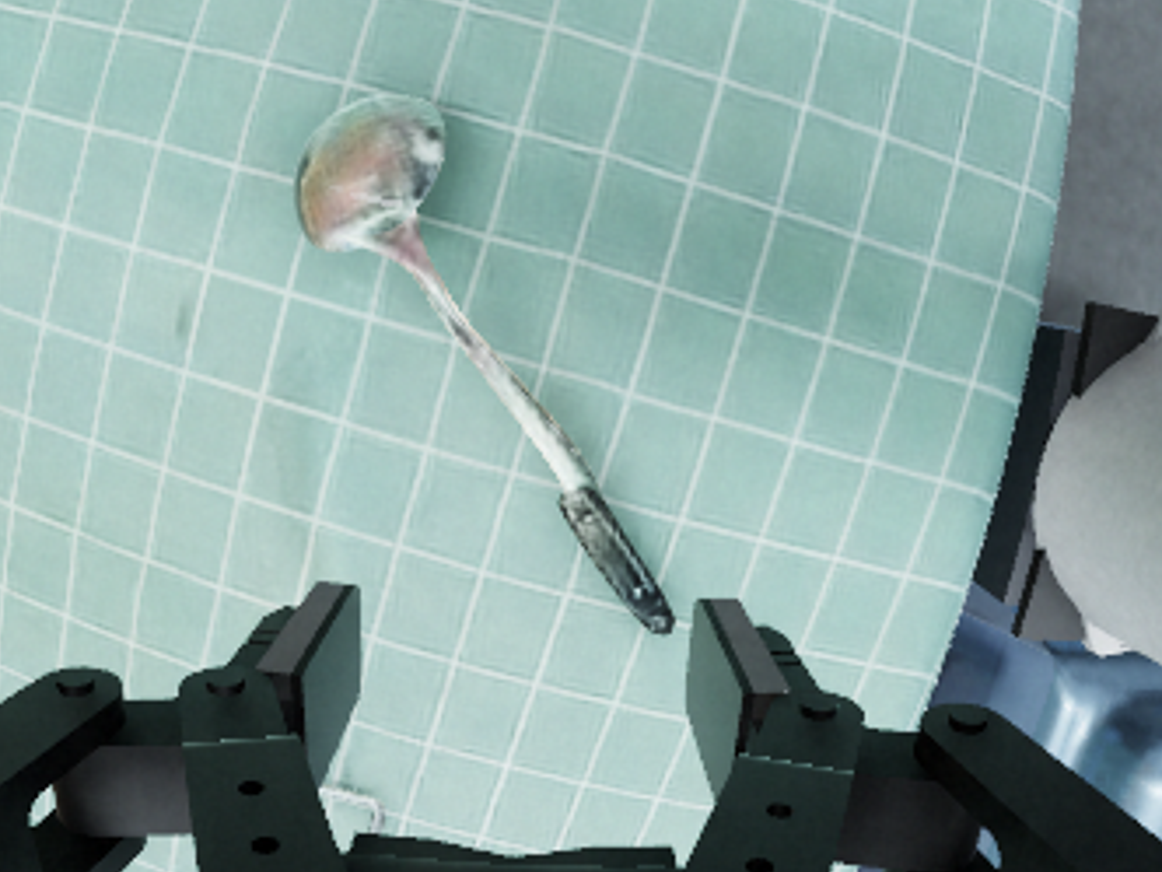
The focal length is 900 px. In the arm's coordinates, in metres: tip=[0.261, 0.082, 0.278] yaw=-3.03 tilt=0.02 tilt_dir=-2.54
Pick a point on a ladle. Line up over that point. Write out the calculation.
Ladle: at (372, 187)
Where the gripper would land: (528, 424)
Offset right in the image ≈ -0.060 m
Offset up in the image ≈ 0.088 m
Image right, in the arm's axes = (cos(yaw), sin(yaw)) = (cos(-3.03), sin(-3.03)) = (-0.994, -0.111)
Image up, in the arm's axes = (-sin(yaw), cos(yaw)) = (0.111, -0.994)
Move = offset right · image right + offset up · image up = -0.060 · (-0.994, -0.111) + 0.088 · (0.111, -0.994) = (0.069, -0.081) m
New position = tip + move = (0.261, 0.082) + (0.069, -0.081) = (0.330, 0.001) m
Length of the move = √(0.069² + (-0.081)²) = 0.106 m
Lined up before the move (within 0.02 m)? 0.106 ≥ 0.02, so no
